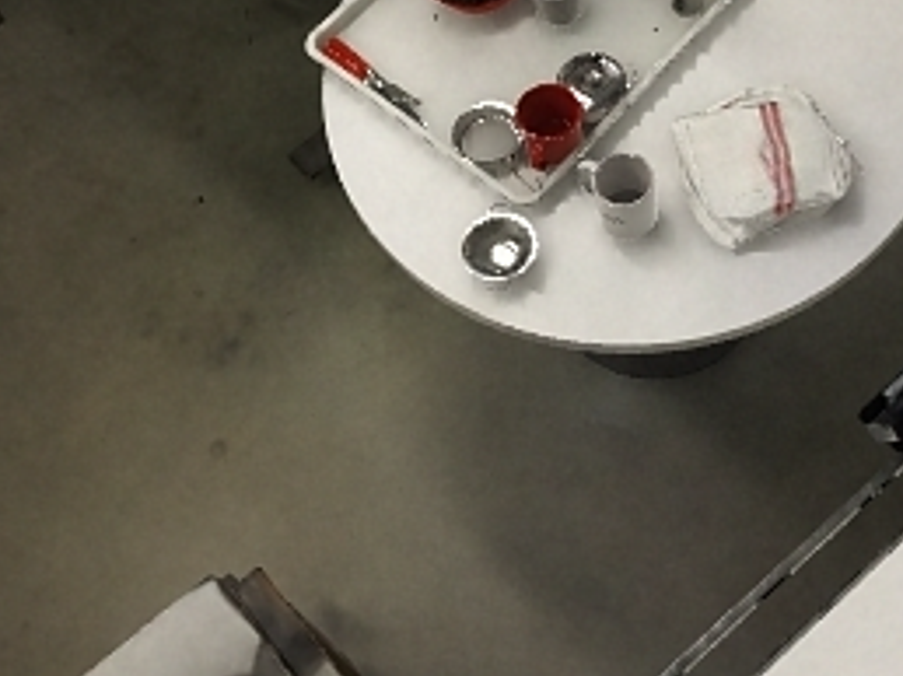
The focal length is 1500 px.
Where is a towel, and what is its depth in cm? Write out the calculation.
Position in the image: (750, 166)
Endpoints: (700, 178), (832, 136)
Span in the image = √((832 - 700)² + (178 - 136)²) = 139 px
Physical span ≈ 18.5 cm
Depth = focal length × physical span / span in the image = 1500 × 18.5 / 139 = 199.6 cm
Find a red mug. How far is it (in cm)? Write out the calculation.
Position in the image: (547, 131)
Endpoints: (538, 84), (566, 160)
Span in the image = √((566 - 538)² + (160 - 84)²) = 81 px
Physical span ≈ 11.1 cm
Depth = focal length × physical span / span in the image = 1500 × 11.1 / 81 = 205.6 cm
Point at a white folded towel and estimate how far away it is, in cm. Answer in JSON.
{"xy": [736, 232], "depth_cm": 199.0}
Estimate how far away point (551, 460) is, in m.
2.682
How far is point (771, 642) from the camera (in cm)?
251.2
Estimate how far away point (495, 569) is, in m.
2.606
